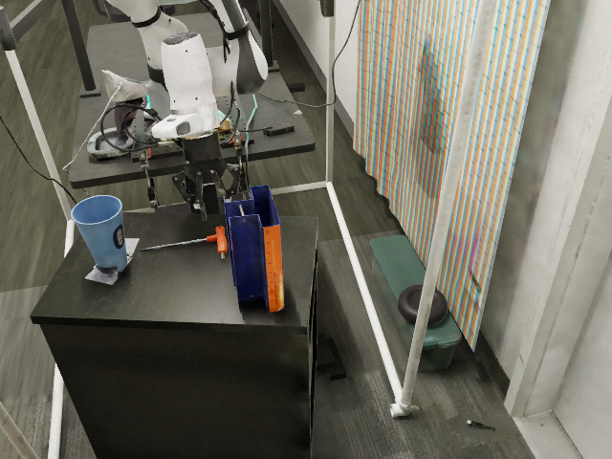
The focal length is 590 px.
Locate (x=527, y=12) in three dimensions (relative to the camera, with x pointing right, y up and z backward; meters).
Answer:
(0.519, 0.508, -1.392)

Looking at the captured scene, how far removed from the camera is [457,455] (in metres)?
1.88

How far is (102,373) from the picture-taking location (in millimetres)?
1163

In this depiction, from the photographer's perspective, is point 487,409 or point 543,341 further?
point 487,409

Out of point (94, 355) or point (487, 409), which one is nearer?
point (94, 355)

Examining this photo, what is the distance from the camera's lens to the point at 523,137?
1.66 m

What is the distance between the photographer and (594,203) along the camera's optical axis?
1447 millimetres

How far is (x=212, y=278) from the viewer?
3.688 ft

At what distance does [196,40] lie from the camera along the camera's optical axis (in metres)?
1.08

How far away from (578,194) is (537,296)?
377mm

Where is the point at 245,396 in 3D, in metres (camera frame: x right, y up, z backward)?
(-0.120, -0.328, -1.167)

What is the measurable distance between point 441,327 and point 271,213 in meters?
1.22

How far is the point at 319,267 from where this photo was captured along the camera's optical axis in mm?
2605

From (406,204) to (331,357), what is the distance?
0.72 metres

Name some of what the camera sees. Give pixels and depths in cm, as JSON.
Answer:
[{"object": "blue cup", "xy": [107, 214], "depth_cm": 113.5}, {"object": "blue rack", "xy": [251, 236], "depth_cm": 98.5}]

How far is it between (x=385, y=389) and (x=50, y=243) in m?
1.71

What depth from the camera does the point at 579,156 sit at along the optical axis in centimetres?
141.2

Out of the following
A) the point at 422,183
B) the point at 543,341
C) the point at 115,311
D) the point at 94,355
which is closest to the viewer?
the point at 115,311
